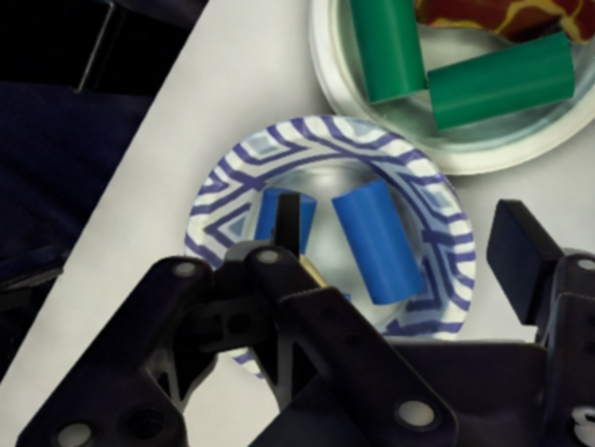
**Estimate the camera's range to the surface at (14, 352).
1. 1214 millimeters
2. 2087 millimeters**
1.

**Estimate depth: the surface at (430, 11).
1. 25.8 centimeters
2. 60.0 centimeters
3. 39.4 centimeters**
1.

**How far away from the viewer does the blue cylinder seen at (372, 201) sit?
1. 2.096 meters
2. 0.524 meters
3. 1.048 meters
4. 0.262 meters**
4.

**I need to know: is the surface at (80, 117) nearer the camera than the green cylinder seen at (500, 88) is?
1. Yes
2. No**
2.

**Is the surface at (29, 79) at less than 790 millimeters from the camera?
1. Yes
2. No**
1.

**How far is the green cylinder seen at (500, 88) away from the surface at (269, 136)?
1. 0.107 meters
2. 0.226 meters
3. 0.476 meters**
1.

